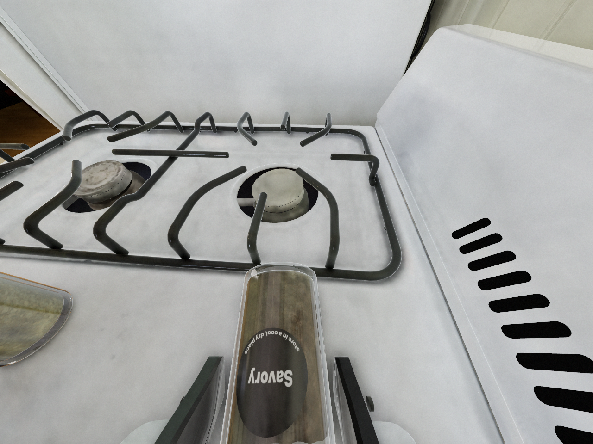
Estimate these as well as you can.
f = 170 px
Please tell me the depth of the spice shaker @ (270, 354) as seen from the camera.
6.6cm.
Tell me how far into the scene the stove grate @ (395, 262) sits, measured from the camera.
13.3cm.
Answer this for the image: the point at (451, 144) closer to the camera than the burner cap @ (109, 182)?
Yes.
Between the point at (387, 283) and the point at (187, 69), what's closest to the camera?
The point at (387, 283).
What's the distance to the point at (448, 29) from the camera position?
17.8cm.
